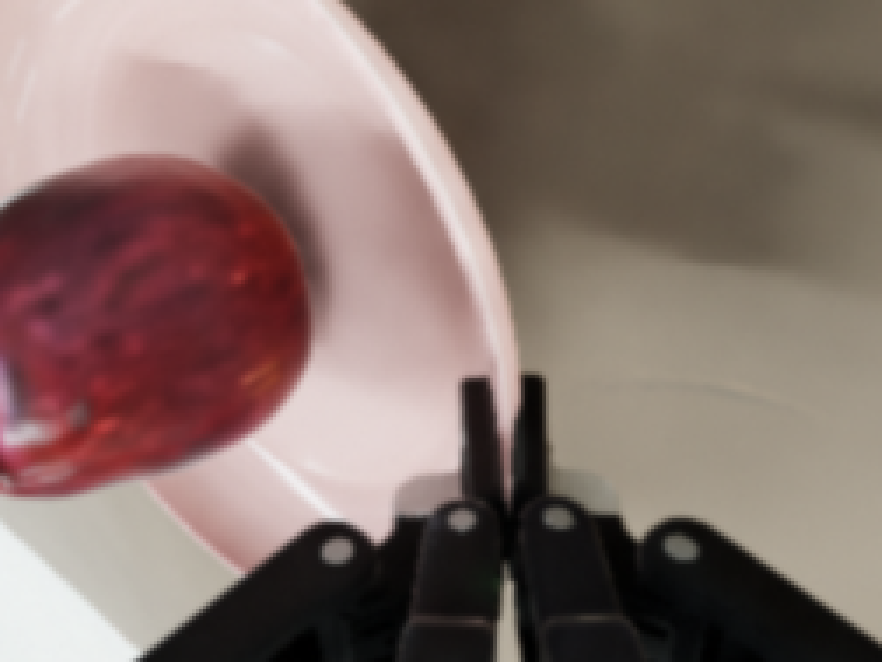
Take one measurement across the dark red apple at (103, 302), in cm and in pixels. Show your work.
Real size ~ 6.9 cm
Edges: (42, 180), (186, 468)
Size in the image = sqrt((186 - 42)**2 + (468 - 180)**2) = 322 px
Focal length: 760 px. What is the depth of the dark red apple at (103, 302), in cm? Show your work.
Depth = focal length * real size / size in the image = 760 * 6.9 / 322 = 16.3 cm
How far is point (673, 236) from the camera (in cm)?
19.6
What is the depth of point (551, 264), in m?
0.221
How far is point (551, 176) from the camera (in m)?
0.210
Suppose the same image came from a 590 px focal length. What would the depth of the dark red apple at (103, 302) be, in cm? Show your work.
Depth = focal length * real size / size in the image = 590 * 6.9 / 322 = 12.6 cm
